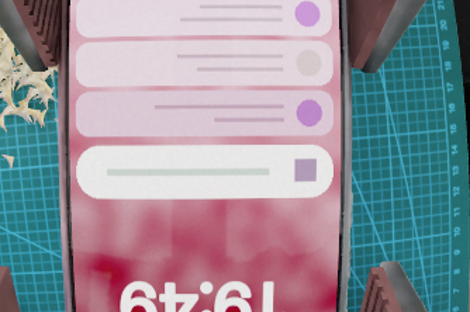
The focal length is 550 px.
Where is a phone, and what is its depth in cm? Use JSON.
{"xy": [241, 270], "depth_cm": 13.4}
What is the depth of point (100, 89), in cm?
13.3
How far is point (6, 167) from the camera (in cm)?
24.5
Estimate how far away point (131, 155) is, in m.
0.13
